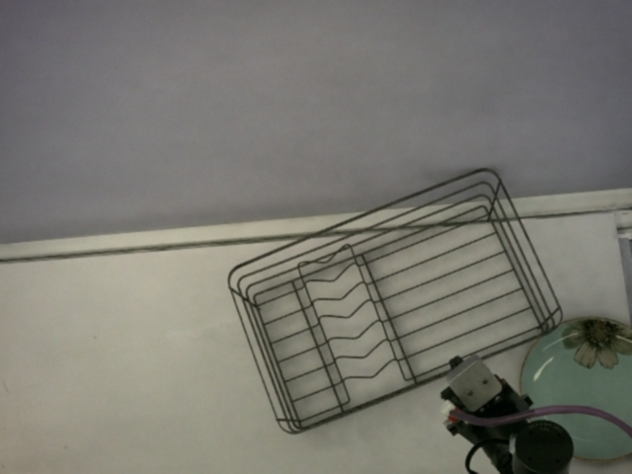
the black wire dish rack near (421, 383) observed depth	5.0ft
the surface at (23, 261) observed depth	5.8ft
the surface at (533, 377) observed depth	5.2ft
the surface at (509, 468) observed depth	3.9ft
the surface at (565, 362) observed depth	5.2ft
